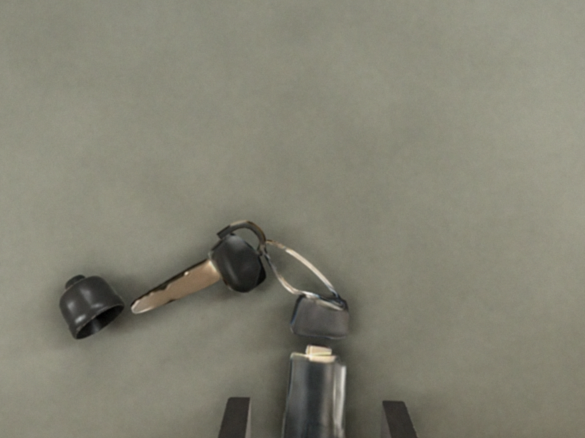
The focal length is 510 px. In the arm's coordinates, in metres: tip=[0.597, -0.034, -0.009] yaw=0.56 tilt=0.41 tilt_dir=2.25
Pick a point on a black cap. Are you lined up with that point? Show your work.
Black cap: pixel (90, 304)
Spot straight below the gripper: (315, 411)
Error right in the image ~ -0.077 m
Error up in the image ~ 0.034 m
Image right, in the arm's axes = (cos(yaw), sin(yaw)) = (cos(0.56), sin(0.56)) = (0.847, 0.531)
Image up, in the arm's axes = (-sin(yaw), cos(yaw)) = (-0.531, 0.847)
Move = error right * image right + error up * image up = -0.077 * (0.847, 0.531) + 0.034 * (-0.531, 0.847) = (-0.083, -0.012) m
Goal = tip + move = (0.597, -0.034) + (-0.083, -0.012) = (0.514, -0.046) m
Distance to move = sqrt((-0.083)**2 + (-0.012)**2) = 0.084 m
Lined up (within 0.02 m)? 0.084 >= 0.02, so no
